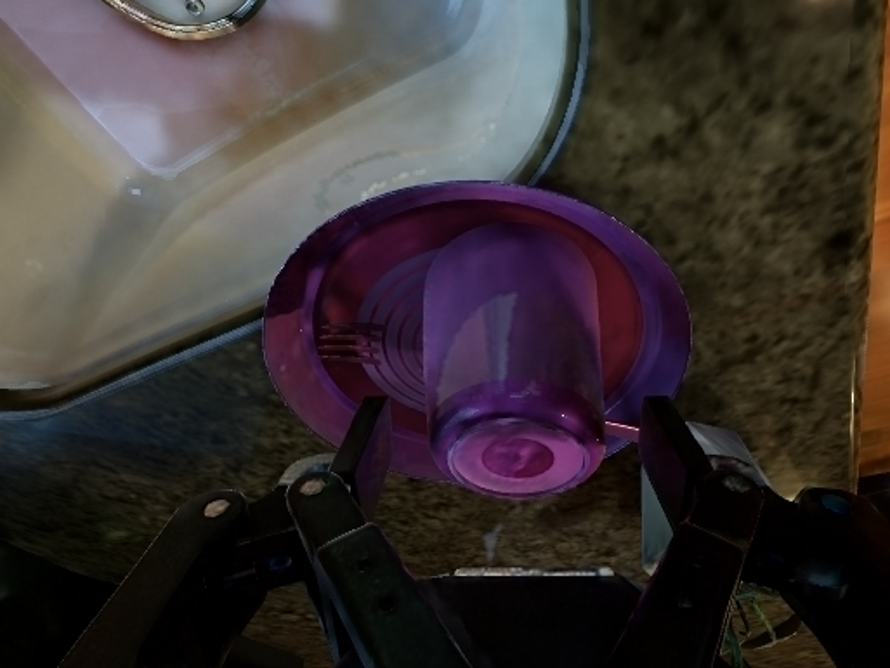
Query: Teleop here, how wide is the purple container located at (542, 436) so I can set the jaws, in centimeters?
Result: 6.0
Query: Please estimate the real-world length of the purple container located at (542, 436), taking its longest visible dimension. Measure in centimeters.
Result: 10.1
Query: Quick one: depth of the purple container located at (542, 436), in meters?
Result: 0.143
